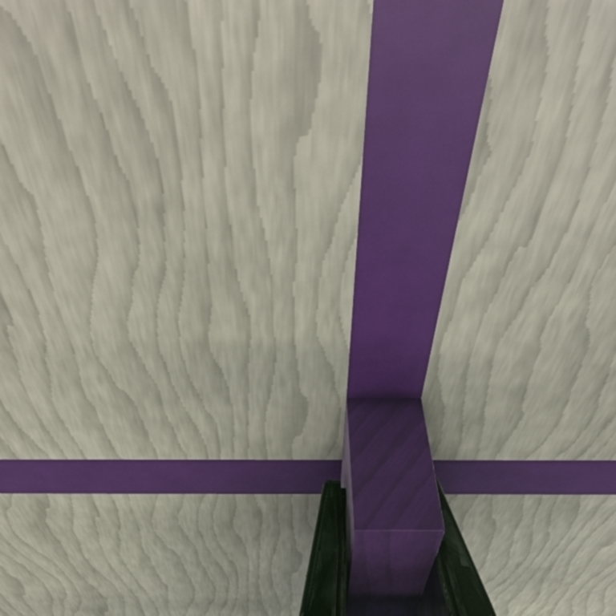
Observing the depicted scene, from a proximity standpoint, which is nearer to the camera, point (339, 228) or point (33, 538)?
point (339, 228)

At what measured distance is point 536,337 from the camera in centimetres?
9.7

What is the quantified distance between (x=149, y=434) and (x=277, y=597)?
0.09m

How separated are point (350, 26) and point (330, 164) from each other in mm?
17

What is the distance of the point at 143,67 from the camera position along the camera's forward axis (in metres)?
0.07

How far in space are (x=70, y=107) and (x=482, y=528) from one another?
0.421 ft

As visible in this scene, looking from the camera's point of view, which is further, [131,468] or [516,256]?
[131,468]

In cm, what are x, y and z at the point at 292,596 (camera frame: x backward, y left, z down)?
(-17.1, 0.5, 8.5)

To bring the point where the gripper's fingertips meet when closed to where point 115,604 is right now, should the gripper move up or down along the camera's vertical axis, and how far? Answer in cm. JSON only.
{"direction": "down", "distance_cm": 4.7}

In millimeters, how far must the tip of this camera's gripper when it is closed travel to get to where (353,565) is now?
22

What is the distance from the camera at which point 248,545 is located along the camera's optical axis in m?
0.15

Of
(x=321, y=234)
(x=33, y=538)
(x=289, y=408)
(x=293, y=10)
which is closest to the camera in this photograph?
(x=293, y=10)

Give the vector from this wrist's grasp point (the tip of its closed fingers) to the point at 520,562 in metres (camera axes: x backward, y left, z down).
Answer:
(-0.038, -0.043, 0.025)

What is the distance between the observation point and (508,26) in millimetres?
64

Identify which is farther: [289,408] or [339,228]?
[289,408]

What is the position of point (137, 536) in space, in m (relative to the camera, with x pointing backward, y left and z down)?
(-0.146, 0.043, 0.058)

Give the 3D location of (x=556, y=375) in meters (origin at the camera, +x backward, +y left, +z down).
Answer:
(-0.103, -0.044, 0.012)

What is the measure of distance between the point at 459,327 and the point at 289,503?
64mm

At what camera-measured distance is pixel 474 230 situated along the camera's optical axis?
0.270 feet

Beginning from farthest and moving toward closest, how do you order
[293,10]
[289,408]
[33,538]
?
[33,538]
[289,408]
[293,10]

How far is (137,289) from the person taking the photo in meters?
0.09

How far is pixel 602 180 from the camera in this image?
7.7cm

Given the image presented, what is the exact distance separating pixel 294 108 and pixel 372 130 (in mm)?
10

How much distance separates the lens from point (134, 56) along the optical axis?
0.217 feet

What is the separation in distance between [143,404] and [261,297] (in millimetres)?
36

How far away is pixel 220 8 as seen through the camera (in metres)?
0.06

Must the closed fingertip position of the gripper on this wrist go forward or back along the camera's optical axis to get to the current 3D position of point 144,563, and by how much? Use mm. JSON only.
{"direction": "forward", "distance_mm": 39}
